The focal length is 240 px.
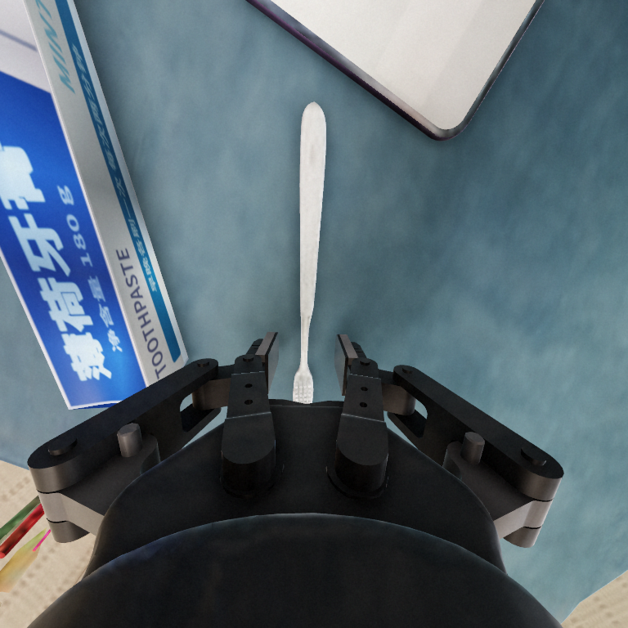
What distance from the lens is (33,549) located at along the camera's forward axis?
0.125 metres

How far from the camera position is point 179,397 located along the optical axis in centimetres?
8.5

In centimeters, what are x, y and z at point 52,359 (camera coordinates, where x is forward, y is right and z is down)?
(12.1, -13.4, 2.3)

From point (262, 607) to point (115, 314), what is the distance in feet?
0.449

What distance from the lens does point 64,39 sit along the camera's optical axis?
0.103 metres

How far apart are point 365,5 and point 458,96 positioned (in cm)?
6.4

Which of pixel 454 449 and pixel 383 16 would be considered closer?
pixel 454 449

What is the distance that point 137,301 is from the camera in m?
0.125

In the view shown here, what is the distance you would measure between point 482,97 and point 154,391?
0.211 m

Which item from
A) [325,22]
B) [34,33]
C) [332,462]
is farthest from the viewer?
[325,22]

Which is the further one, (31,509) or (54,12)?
(31,509)

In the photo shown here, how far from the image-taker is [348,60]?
4.78 inches

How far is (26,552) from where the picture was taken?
127mm

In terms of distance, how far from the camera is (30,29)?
0.085 metres

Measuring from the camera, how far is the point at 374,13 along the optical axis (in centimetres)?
11.7

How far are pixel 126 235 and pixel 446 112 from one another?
184 millimetres

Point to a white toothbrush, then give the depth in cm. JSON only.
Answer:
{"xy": [313, 180], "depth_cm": 13.5}

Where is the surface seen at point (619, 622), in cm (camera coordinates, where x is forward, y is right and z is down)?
(47.2, 61.0, 61.7)
